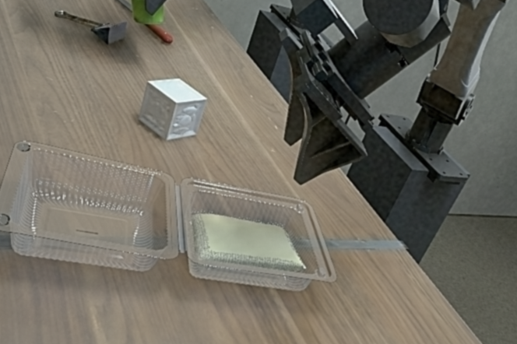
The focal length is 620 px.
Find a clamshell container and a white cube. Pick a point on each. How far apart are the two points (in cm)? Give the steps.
Clamshell container: at (127, 192), depth ≈ 61.9 cm
White cube: at (178, 103), depth ≈ 74.1 cm
Gap across the image ≈ 11.6 cm
Depth gap = 74.1 - 61.9 = 12.2 cm
Distance = sqrt(gap across the image^2 + depth gap^2) = sqrt(11.6^2 + 12.2^2) = 16.8 cm
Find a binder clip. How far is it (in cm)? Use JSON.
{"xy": [114, 31], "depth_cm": 92.2}
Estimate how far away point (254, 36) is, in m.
1.414
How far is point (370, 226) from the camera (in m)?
0.791
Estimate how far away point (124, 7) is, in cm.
107.1
